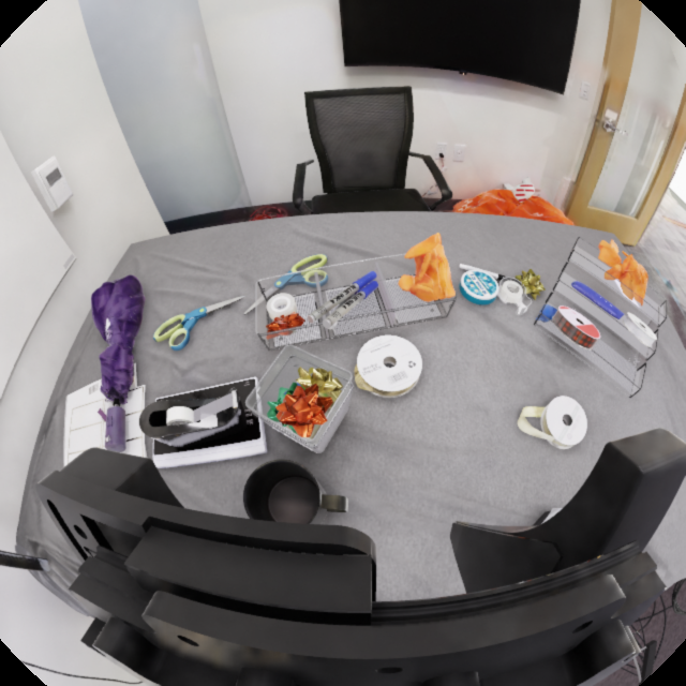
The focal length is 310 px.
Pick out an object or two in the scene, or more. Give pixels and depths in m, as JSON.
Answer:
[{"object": "purple umbrella", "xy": [107, 303], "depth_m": 0.530}, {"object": "white ribbon spool", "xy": [368, 375], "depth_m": 0.457}, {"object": "black tape dispenser", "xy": [224, 409], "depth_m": 0.399}, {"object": "chair", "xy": [369, 174], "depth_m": 1.284}, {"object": "large organizer", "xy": [610, 356], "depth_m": 0.450}]

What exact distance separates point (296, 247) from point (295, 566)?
2.289 ft

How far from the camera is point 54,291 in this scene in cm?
50.7

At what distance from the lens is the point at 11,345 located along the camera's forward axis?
38.5cm

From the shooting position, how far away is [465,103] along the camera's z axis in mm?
1312

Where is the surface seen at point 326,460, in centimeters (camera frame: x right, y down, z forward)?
(-2.3, 16.3, 41.3)

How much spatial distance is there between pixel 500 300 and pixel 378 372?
0.967 feet

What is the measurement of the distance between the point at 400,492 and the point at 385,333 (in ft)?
0.855

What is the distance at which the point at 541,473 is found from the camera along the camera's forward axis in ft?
1.202

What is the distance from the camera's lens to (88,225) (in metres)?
0.596

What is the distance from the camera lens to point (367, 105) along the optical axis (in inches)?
40.87

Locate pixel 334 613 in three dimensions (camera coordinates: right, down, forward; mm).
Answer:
(-1, 26, 22)

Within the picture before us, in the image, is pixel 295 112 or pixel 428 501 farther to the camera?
pixel 295 112

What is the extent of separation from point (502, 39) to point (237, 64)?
1390 millimetres

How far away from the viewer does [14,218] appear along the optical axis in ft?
1.166

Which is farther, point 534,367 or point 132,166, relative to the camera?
point 132,166

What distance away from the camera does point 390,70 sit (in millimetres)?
1201
